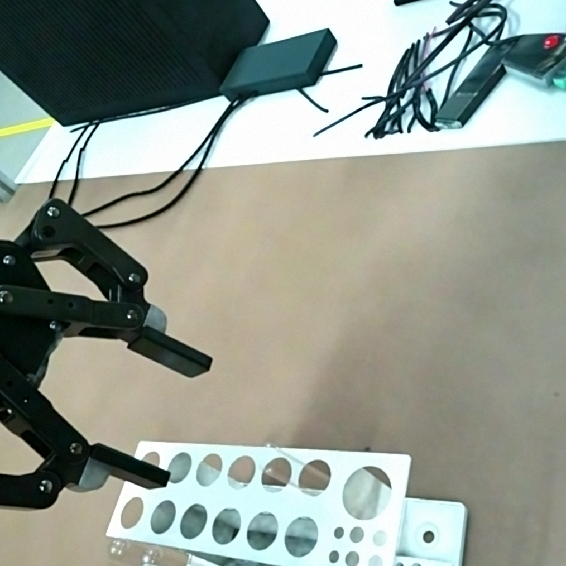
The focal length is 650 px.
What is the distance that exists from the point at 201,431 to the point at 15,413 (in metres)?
0.354

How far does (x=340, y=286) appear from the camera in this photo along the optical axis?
0.607 meters

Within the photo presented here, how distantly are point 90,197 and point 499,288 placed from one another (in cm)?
70.5

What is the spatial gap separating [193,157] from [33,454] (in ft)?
1.414

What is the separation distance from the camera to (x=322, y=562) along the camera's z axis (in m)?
0.356

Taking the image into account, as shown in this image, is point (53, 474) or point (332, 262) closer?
point (53, 474)

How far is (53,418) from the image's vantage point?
0.885 ft

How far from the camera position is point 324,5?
936 mm

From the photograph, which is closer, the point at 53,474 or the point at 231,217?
the point at 53,474

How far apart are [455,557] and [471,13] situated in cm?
53.9

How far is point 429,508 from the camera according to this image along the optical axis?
43.6 centimetres

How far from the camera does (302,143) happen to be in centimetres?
77.8

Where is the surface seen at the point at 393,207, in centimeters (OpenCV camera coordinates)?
(10.6, -7.2, 62.6)

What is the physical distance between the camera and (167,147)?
97.1 cm

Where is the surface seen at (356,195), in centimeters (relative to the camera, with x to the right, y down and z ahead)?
(7.5, -8.9, 66.5)

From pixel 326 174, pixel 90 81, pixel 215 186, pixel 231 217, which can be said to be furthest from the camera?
pixel 90 81

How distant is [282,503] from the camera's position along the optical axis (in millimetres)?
393
